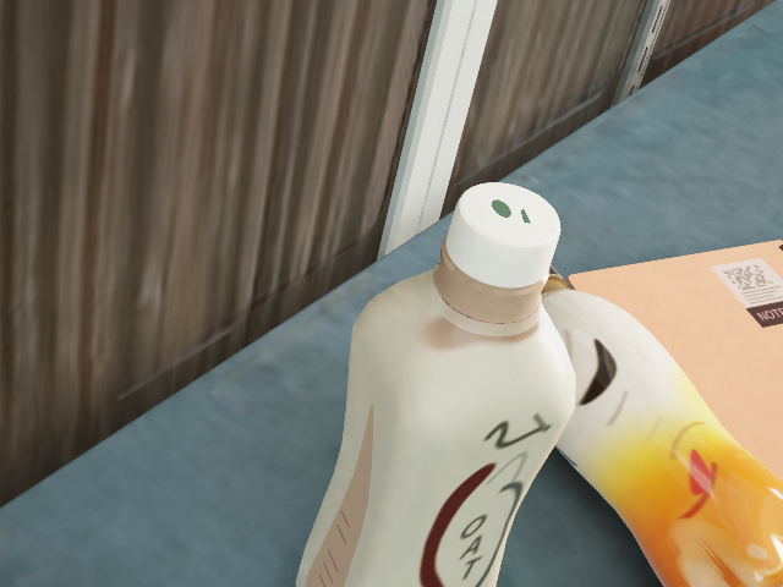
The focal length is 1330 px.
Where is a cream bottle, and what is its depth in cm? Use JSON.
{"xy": [426, 427], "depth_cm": 39.1}
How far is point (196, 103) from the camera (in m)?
0.578
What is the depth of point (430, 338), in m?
0.393
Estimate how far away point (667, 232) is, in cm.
76.3
